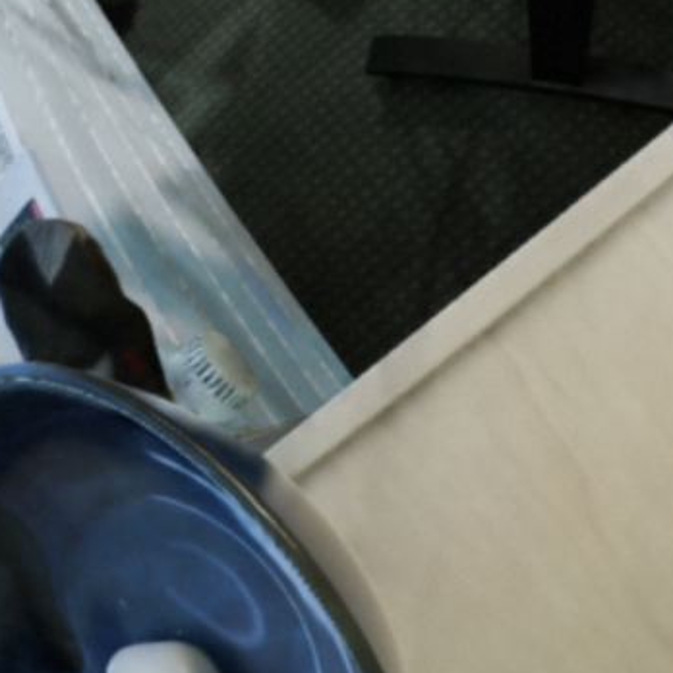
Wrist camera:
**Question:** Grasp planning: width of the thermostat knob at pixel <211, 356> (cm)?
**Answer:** 6.0

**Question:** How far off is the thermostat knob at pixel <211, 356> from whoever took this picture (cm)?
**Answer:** 40.8

